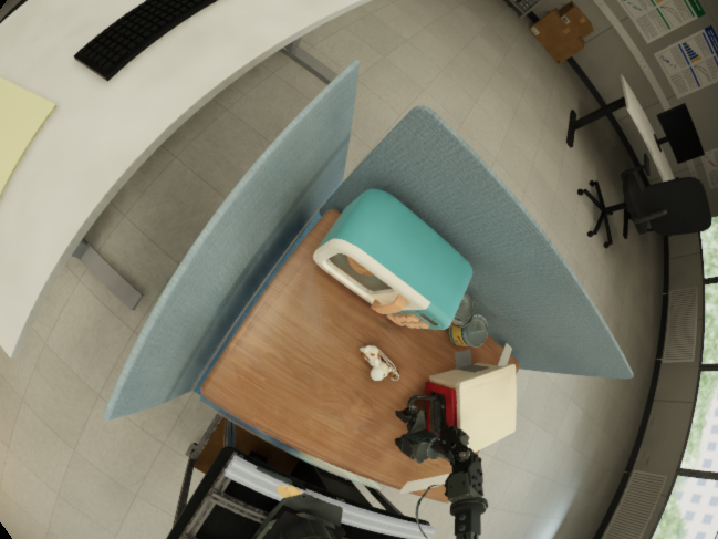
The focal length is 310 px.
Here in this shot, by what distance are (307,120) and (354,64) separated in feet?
0.456

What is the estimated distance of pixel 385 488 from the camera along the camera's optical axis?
1169mm

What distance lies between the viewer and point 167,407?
90.6cm

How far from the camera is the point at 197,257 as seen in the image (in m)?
0.317

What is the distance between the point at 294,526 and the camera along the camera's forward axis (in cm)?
39.0

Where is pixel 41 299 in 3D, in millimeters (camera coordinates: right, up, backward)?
(-479, -47, -291)

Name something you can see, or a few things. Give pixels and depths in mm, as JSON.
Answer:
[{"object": "wooden cabinet", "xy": [484, 396], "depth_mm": 490}, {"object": "black keyboard", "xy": [155, 24], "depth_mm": 367}, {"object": "white brown toy", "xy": [376, 373], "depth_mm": 501}, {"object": "teal toy microwave", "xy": [360, 254], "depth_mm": 382}]

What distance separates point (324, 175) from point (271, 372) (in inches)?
15.21

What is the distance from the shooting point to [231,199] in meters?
0.332

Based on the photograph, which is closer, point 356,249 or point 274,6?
point 356,249

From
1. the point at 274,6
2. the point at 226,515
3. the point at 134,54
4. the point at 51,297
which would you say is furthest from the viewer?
the point at 51,297

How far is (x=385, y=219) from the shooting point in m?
0.401

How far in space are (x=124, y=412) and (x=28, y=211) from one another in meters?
0.347

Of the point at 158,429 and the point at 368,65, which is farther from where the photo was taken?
the point at 368,65

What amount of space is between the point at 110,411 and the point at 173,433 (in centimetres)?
88.9

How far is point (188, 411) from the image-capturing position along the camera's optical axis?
935 millimetres

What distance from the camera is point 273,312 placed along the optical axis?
0.477m

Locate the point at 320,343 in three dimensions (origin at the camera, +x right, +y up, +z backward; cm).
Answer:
(-6.4, -12.2, -49.9)
